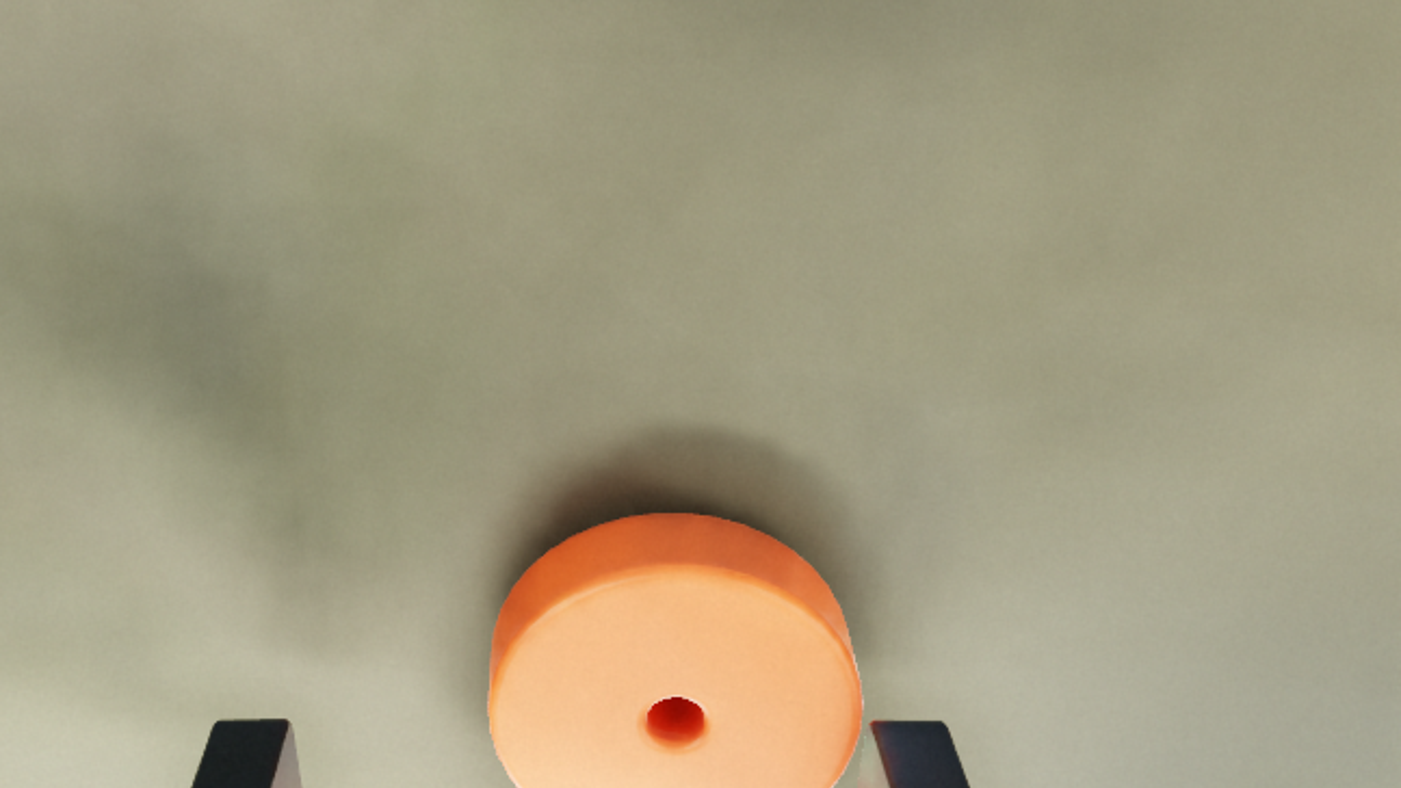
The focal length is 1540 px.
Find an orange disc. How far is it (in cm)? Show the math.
Location: (713, 724)
Edge pixels: (489, 684), (859, 684)
Size in the image = 859 - 489 = 370 px
Real size: about 3.3 cm
Distance from the camera = focal length * real size / size in the image = 1540 * 3.3 / 370 = 13.7 cm
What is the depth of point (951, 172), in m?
0.123
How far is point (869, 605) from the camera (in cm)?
14.8
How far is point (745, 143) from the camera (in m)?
0.122
